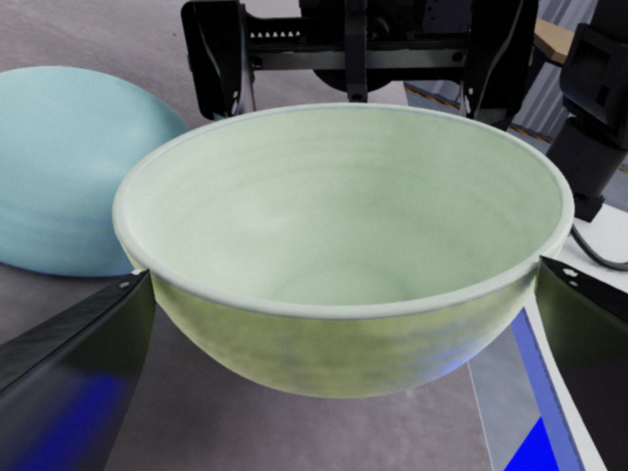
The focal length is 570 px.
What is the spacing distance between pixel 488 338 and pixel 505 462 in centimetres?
131.0

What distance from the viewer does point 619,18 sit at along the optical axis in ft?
1.402

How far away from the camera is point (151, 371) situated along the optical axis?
226mm

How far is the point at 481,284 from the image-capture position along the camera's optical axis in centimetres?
12.6

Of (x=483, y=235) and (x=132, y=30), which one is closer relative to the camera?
(x=483, y=235)

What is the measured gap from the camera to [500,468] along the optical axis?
1.280 meters

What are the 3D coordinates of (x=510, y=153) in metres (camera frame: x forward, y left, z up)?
(0.196, -0.068, 0.028)

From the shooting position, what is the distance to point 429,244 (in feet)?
0.727

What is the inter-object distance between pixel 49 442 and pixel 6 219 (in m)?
0.169

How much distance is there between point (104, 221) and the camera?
247 millimetres

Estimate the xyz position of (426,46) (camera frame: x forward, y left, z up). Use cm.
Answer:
(27.9, -5.5, 9.3)

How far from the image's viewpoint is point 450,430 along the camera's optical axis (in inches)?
9.98

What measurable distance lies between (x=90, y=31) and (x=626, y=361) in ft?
1.637

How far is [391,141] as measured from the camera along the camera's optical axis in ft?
0.760

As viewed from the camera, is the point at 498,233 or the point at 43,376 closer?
the point at 43,376

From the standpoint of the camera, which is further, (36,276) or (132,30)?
(132,30)

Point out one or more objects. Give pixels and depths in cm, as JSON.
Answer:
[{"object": "green bowl", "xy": [241, 204], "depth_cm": 22.7}]

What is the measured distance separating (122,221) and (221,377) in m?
0.101
